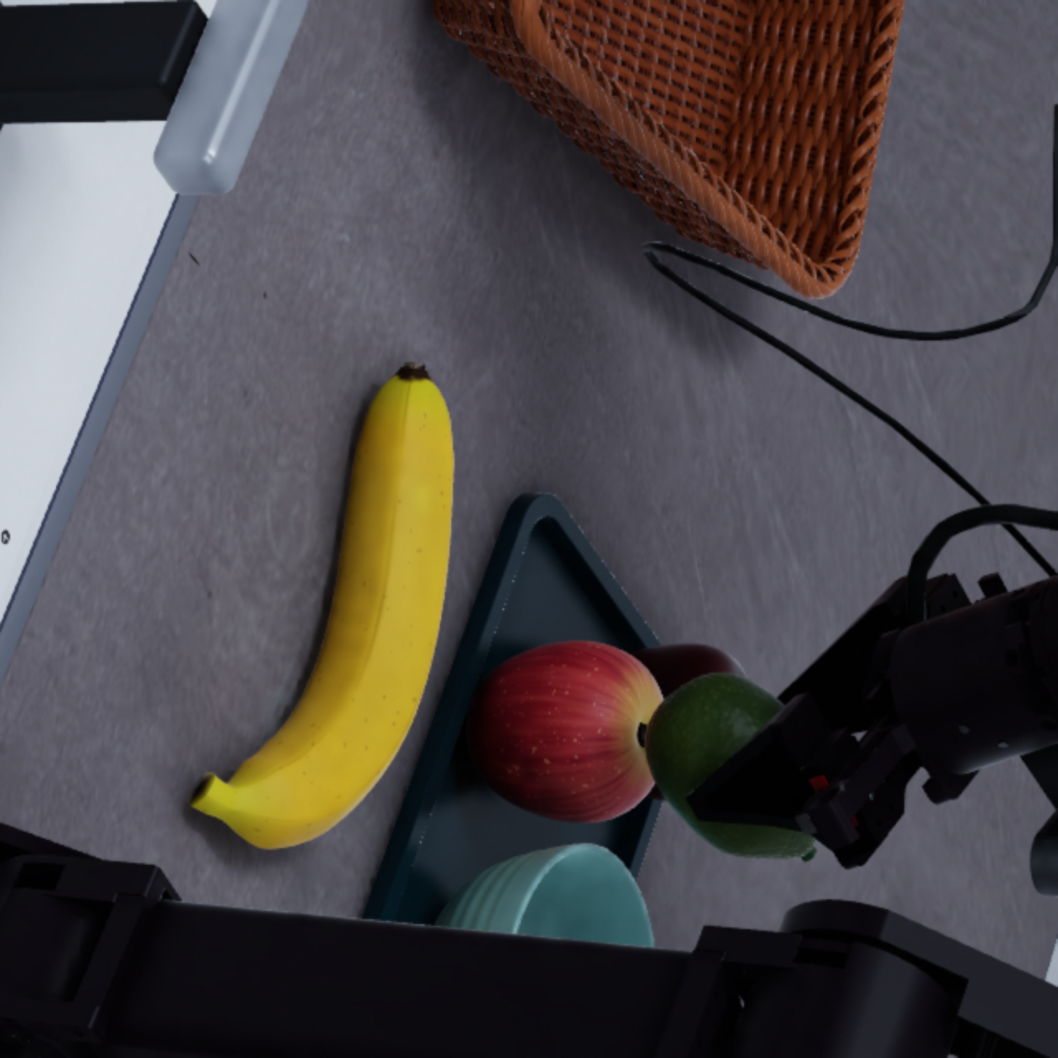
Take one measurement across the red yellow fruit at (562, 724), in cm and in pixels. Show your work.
Physical size ≈ 6.8 cm
Edges: (553, 819), (571, 641)
Size in pixels = √((571 - 553)² + (819 - 641)²) = 179 px
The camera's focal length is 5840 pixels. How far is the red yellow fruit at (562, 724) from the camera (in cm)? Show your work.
Depth = focal length · physical size / size in pixels = 5840 · 6.8 / 179 = 221.9 cm
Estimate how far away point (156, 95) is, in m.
1.897
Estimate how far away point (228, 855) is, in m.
2.108
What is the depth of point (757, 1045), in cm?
165.6
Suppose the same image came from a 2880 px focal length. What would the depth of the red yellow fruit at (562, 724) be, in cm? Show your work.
Depth = focal length · physical size / size in pixels = 2880 · 6.8 / 179 = 109.4 cm
